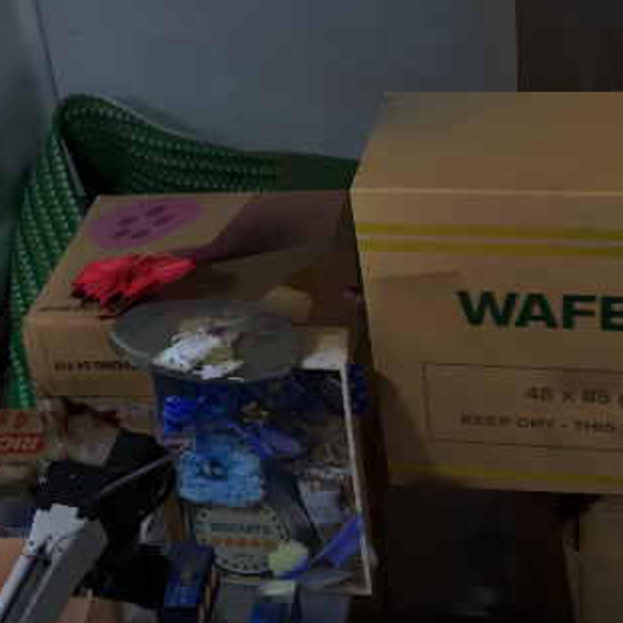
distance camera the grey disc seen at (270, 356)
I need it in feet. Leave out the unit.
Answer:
5.9
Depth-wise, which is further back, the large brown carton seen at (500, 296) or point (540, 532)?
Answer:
point (540, 532)
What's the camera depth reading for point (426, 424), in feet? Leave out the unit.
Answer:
6.1
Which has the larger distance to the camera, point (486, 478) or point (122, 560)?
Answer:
point (486, 478)
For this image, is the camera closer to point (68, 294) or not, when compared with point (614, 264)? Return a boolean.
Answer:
False
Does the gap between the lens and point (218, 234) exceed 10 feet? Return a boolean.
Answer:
False
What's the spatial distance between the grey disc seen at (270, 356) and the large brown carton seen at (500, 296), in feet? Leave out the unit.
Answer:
1.0
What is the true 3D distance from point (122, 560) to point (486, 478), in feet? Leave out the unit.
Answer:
1.9
